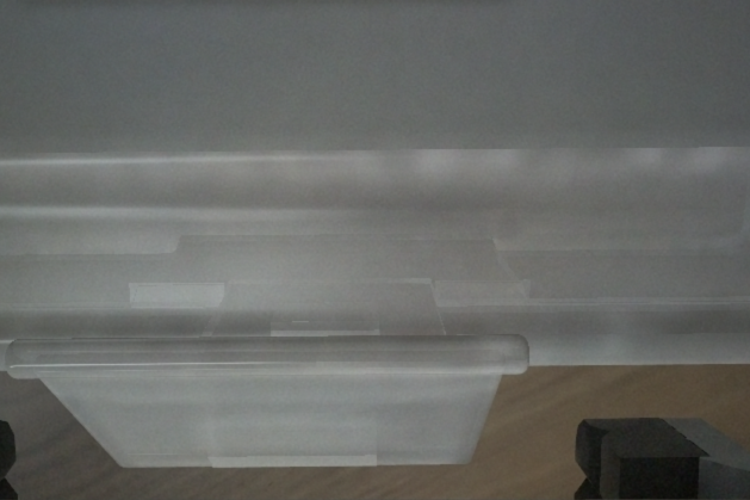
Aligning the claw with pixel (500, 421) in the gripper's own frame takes 2.2 inches right and 1.8 inches down.
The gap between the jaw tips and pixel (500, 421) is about 7.2 inches.
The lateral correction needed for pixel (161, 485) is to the left.
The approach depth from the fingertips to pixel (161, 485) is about 6.8 inches.
